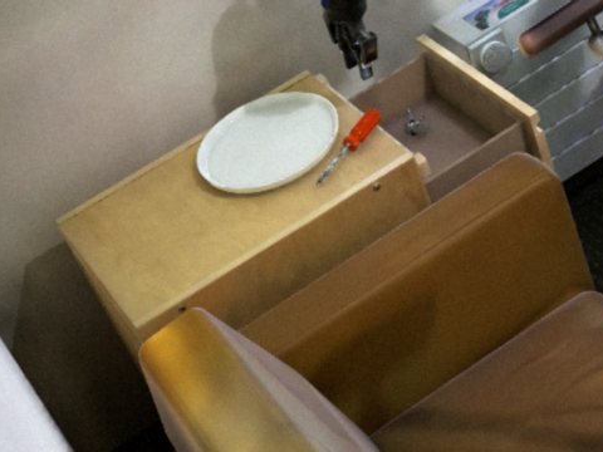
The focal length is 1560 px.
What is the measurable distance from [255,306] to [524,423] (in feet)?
1.587

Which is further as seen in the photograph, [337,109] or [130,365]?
[130,365]

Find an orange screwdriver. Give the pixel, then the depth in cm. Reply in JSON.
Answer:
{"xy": [372, 117], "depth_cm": 268.0}

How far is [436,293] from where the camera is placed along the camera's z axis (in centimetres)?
250.9

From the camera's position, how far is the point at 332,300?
8.069ft

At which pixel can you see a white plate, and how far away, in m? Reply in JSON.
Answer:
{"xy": [266, 124], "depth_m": 2.802}

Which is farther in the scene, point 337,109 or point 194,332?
point 337,109

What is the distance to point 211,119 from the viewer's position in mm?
2978

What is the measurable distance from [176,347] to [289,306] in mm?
299

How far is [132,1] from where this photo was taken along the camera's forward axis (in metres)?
2.792

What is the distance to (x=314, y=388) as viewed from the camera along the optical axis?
8.013 ft

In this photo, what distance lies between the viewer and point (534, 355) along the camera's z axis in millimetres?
2550

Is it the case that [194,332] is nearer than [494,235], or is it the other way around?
[194,332]

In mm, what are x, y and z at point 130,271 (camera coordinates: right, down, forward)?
(-287, 77, 2619)

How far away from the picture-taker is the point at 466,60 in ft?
10.035

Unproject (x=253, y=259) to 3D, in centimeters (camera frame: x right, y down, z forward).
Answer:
(-7.9, 5.4, 254.1)

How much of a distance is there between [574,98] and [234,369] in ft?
4.356

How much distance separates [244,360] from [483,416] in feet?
1.633

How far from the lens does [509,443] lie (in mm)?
2424
